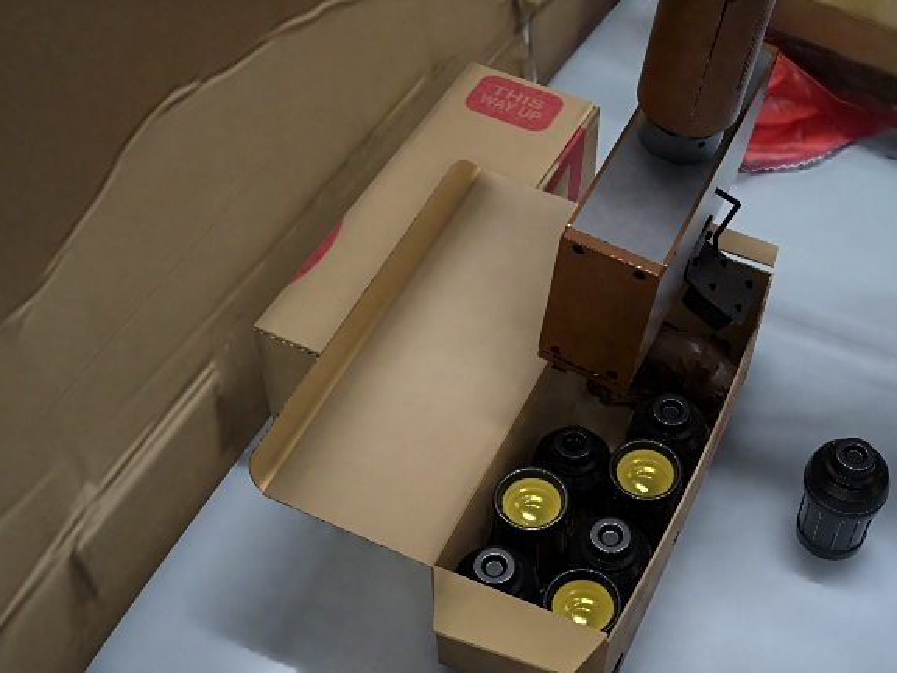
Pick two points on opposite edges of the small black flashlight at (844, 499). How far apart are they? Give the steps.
Physical span ≈ 3.6 cm
Edges: (803, 479), (875, 515)
Span in the image = sqrt((875 - 803)^2 + (515 - 479)^2) = 80 px
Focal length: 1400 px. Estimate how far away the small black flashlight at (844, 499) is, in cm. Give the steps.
Depth = focal length * physical span / span in the image = 1400 * 3.6 / 80 = 63.0 cm
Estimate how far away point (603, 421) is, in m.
0.730
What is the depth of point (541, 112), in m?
0.755
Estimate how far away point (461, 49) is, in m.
0.802
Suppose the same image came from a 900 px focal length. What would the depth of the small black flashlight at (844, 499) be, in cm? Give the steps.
Depth = focal length * physical span / span in the image = 900 * 3.6 / 80 = 40.5 cm
